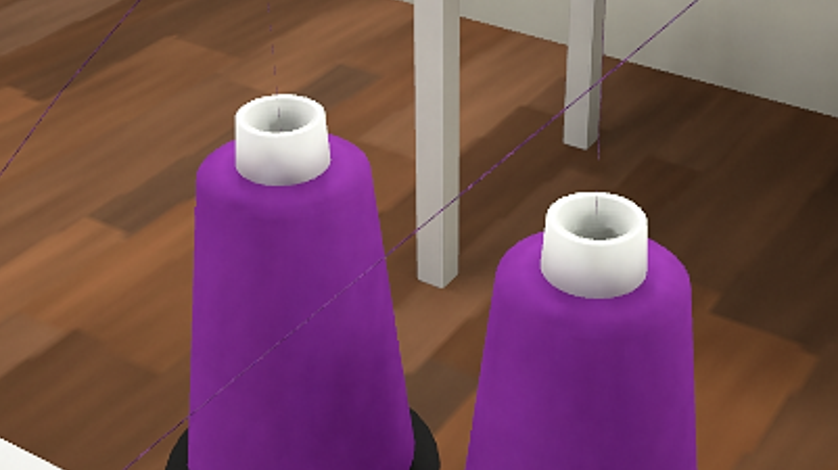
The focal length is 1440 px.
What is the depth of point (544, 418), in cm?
34.7
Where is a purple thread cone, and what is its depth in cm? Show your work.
Position in the image: (283, 212)
Edges: (192, 314), (394, 314)
Size in the image = 394 - 192 = 202 px
True size ≈ 5.7 cm
Depth = focal length · true size / size in the image = 1440 · 5.7 / 202 = 40.6 cm
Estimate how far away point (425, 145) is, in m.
1.927
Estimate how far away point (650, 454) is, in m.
0.352
